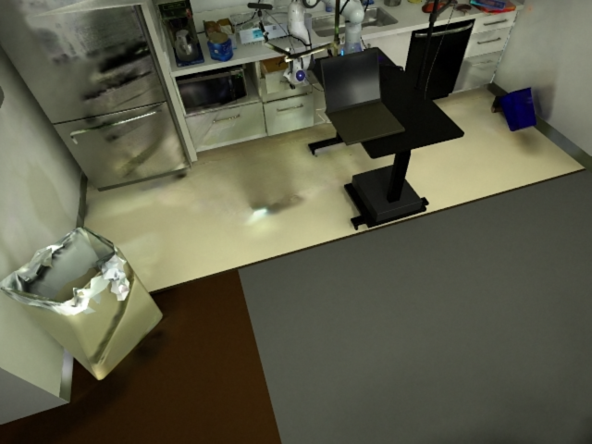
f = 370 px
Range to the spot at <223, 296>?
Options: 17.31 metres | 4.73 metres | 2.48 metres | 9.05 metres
2.48 metres
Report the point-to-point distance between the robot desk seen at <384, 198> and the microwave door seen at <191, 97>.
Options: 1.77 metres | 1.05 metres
1.77 metres
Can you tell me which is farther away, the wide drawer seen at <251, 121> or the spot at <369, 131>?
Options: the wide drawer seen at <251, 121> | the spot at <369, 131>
the wide drawer seen at <251, 121>
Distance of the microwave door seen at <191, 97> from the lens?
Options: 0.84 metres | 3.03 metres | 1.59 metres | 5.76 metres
3.03 metres
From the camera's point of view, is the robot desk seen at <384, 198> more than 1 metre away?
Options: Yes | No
Yes
